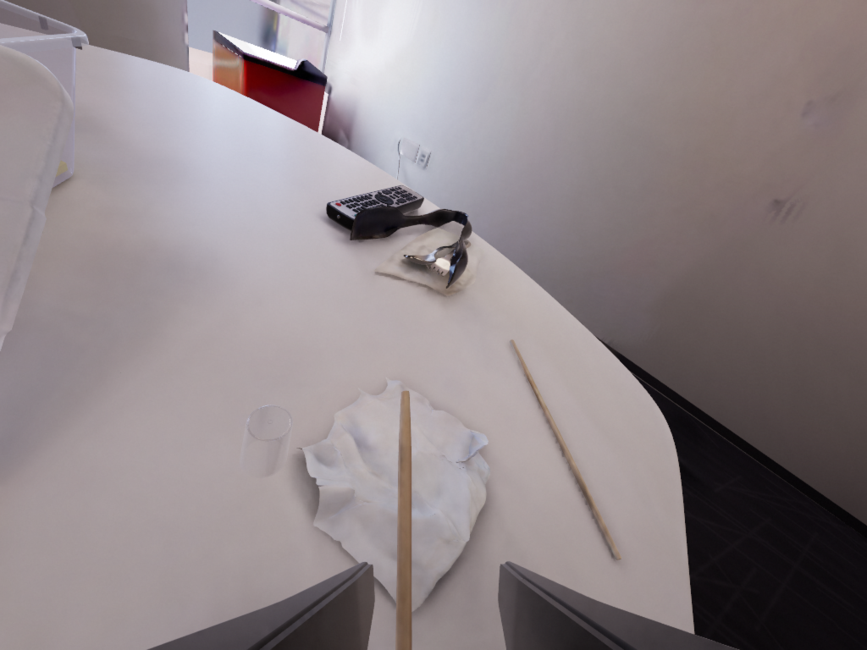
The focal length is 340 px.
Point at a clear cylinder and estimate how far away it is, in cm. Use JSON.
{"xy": [268, 434], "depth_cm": 16.9}
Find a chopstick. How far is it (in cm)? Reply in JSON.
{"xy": [402, 630], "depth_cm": 10.3}
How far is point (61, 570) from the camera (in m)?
0.135
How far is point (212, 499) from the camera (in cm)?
17.1
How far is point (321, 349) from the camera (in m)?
0.273
